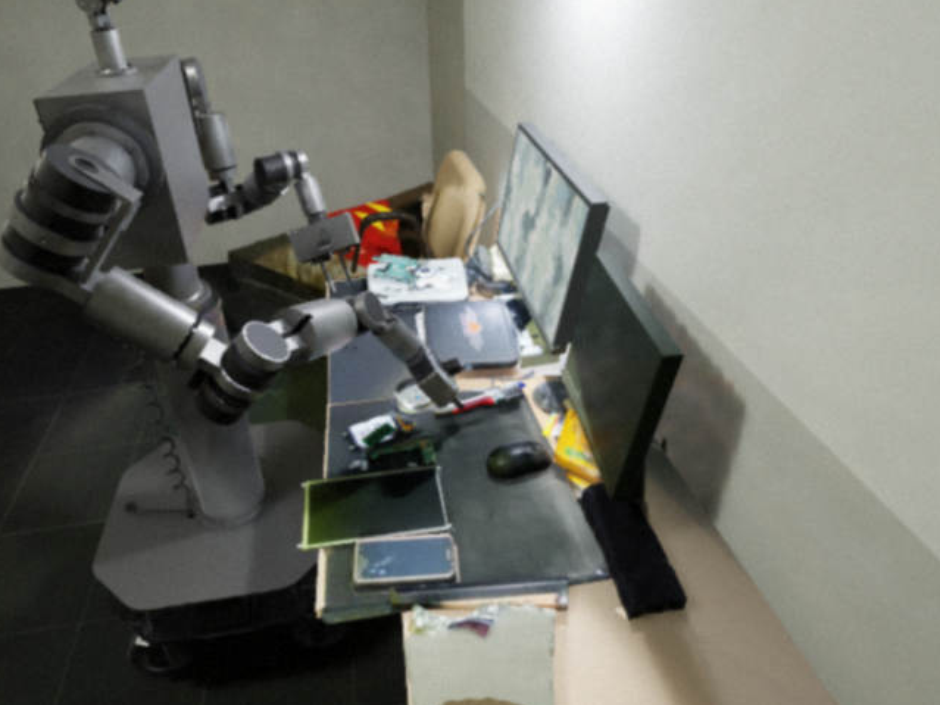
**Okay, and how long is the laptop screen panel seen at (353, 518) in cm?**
23.9

